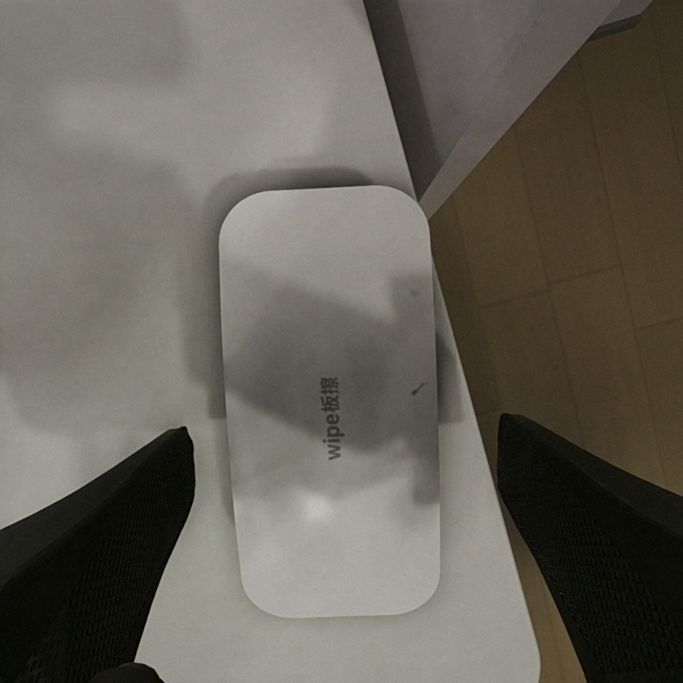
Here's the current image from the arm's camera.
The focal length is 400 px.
**Depth reading at the white eraser at pixel column 351, row 274? Measure in centimeters. A rough figure will do.**
11

**I'd like the distance from the camera to pixel column 131, row 138. Measure in centimeters. A rough figure will do.**
13

**What's the depth to pixel column 212, row 117? Measure in centimeters. A rough figure will do.**
13

**Depth check: is pixel column 465, row 252 in front of pixel column 151, row 93 from the camera's point of view?**
no

